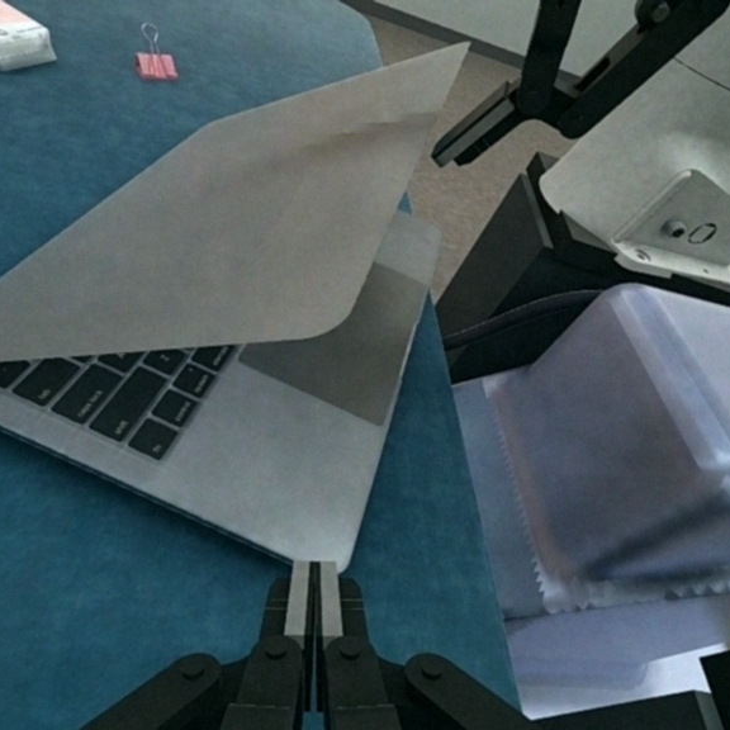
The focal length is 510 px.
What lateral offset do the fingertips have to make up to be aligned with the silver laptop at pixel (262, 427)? left: 0.027 m
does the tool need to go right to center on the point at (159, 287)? no
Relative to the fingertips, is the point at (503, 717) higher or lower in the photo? lower
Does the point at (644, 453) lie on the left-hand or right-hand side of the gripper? right
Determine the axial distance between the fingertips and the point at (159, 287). around 0.032 m
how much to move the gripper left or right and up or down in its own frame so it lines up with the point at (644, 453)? right: 0.232 m and down: 0.025 m
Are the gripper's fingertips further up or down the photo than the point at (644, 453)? down
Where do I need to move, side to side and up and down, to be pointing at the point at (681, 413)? right: 0.247 m and up: 0.007 m
